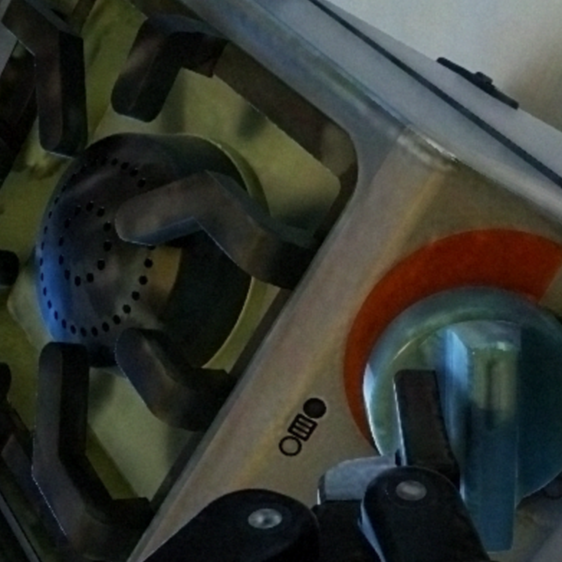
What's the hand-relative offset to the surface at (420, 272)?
0.015m left, 0.022m up and 0.016m forward.
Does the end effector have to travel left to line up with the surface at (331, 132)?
Yes.
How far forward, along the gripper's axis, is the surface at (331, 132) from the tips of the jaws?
0.041m.
